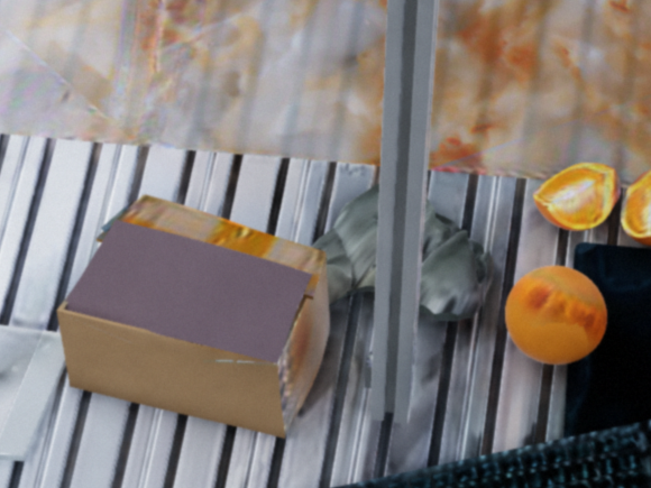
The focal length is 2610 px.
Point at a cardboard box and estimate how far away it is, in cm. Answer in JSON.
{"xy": [244, 321], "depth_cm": 196.3}
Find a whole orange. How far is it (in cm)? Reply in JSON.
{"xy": [539, 327], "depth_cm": 202.7}
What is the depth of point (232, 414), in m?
2.04
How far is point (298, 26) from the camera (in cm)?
229.2
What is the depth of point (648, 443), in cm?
200.8
